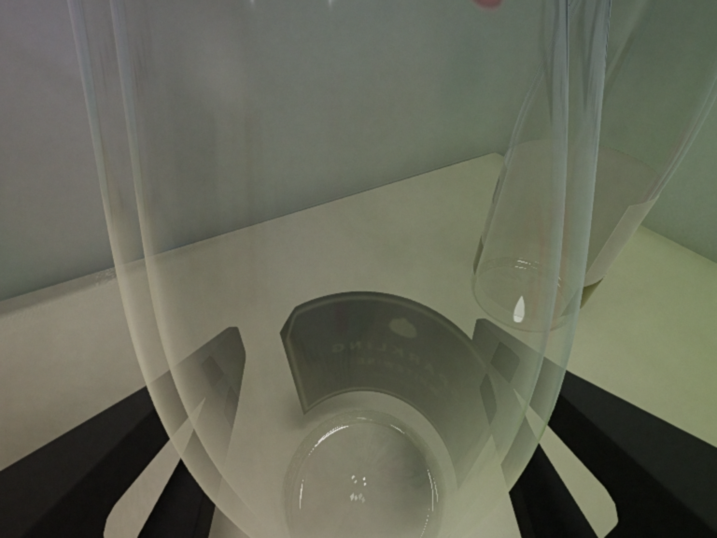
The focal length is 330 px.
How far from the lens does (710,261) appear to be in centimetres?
27.4

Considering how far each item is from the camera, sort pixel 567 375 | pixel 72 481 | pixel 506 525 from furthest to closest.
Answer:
pixel 506 525, pixel 567 375, pixel 72 481

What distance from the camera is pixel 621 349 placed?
0.710 ft

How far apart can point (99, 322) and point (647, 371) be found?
36.6 centimetres

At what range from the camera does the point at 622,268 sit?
0.27 metres

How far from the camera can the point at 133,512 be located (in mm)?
158

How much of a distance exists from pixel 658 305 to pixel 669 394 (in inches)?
2.98

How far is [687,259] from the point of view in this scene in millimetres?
277

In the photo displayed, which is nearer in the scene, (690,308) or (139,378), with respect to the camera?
(139,378)

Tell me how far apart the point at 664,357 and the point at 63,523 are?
0.29 m

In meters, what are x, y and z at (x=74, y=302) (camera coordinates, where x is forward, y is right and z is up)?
(0.256, -0.217, -0.025)

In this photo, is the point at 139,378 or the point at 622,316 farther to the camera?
the point at 622,316

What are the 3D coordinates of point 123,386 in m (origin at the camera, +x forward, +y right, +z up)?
(0.205, -0.144, -0.072)

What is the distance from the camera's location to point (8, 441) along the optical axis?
7.19 inches

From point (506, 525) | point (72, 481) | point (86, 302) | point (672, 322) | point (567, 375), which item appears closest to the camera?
point (72, 481)

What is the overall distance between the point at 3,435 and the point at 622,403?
283 millimetres

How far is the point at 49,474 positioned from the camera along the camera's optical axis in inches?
1.99

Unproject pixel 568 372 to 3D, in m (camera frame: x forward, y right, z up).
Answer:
(0.074, 0.046, -0.023)

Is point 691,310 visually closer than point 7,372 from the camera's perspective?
No

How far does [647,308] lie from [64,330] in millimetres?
416

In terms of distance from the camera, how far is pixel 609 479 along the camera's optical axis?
0.06 m

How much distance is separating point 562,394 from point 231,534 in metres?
0.16
